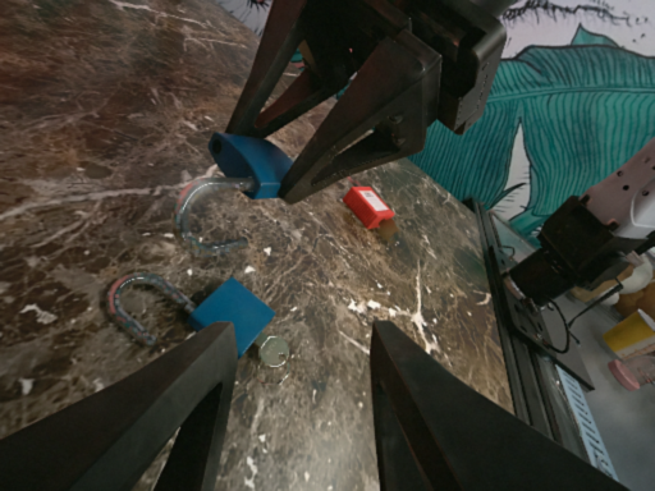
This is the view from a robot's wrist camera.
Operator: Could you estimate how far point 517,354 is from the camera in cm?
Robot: 38.3
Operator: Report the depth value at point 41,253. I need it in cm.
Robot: 16.7
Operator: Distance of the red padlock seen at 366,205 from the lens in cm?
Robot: 36.6
